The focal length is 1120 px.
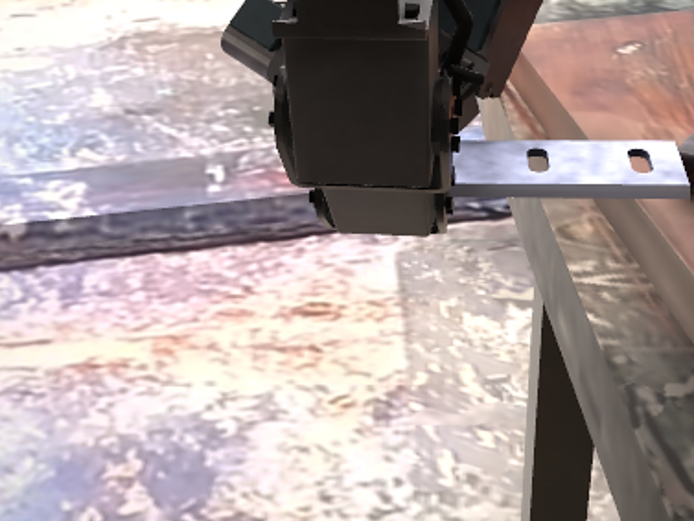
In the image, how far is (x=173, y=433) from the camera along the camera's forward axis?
1.487 m

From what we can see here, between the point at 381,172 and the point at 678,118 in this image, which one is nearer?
the point at 381,172

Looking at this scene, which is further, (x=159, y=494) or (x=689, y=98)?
(x=159, y=494)

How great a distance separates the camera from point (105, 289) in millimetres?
1797

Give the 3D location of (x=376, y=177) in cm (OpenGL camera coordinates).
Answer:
(0.7, 2.0, -26.6)

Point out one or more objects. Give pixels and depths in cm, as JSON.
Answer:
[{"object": "slotted metal plate", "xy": [575, 172], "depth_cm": 35.0}]

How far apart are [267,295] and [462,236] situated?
0.358 metres

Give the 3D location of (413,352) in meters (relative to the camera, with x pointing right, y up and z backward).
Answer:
(0.096, -0.133, -1.620)

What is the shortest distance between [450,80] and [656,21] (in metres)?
0.350

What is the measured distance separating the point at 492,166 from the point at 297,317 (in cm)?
136.3

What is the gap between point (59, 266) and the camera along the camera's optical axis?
1867 millimetres

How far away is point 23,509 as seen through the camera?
1375 millimetres

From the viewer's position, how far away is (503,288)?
5.751 ft

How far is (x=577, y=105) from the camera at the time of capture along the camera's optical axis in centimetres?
49.0

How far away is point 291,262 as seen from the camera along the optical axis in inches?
72.62

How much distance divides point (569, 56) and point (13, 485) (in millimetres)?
1095

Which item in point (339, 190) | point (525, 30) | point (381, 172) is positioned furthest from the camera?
point (525, 30)

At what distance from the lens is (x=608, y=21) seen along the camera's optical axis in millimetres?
575
